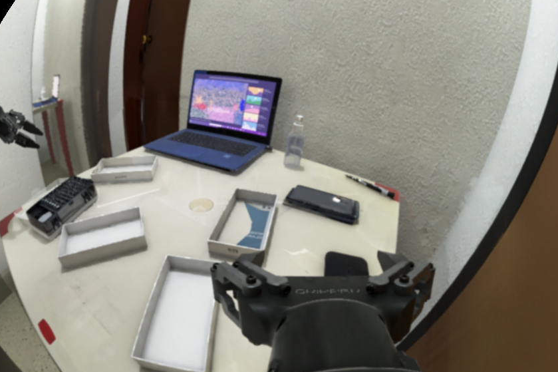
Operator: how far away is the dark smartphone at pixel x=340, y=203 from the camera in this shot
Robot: 544 mm
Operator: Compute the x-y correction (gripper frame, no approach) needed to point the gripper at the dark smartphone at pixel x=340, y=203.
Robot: 56 mm right / 3 mm up
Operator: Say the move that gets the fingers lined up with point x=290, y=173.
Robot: 65 mm left / 70 mm up
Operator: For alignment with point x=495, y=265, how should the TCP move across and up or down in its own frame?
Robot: 336 mm right / 89 mm down
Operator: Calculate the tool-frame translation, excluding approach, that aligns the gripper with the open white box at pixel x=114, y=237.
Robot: 347 mm left / 26 mm down
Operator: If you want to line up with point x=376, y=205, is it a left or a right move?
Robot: right
